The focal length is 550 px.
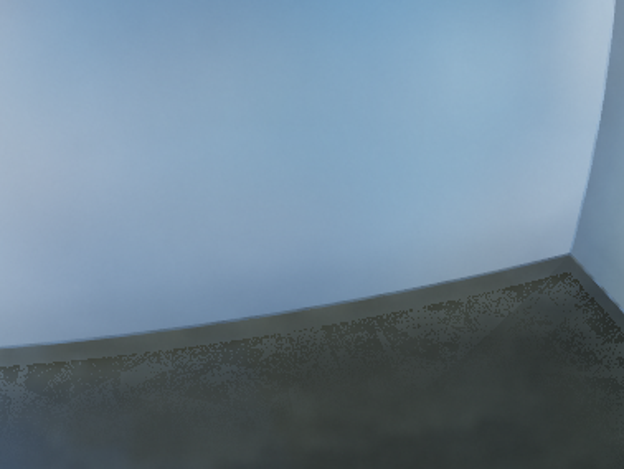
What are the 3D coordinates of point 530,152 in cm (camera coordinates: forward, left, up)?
(51.9, -22.1, 7.8)

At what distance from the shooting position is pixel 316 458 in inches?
16.09

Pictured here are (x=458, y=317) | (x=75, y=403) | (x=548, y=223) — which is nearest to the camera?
(x=75, y=403)

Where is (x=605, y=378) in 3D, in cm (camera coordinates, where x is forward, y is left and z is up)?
(45.3, -27.4, -13.6)

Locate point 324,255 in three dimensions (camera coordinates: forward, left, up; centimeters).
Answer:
(52.6, -1.2, -2.0)

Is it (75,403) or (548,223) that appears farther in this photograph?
(548,223)

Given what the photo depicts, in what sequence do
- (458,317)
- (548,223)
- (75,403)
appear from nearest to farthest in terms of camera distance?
(75,403), (458,317), (548,223)

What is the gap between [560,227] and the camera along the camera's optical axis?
0.58m

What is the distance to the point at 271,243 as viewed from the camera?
19.88 inches

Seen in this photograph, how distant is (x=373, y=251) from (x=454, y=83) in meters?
0.18

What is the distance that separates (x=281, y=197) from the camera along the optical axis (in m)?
0.48

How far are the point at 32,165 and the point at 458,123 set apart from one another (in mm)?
374

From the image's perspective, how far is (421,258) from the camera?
558 millimetres

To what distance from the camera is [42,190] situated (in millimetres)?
424

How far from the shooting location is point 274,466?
0.40 m

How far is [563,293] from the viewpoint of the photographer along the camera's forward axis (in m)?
0.56

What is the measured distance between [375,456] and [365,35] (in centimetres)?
33.2

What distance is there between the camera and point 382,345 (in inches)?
20.10

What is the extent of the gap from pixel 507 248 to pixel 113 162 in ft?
1.36

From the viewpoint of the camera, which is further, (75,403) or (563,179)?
(563,179)

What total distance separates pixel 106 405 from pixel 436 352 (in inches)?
11.95

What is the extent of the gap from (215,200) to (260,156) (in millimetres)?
56
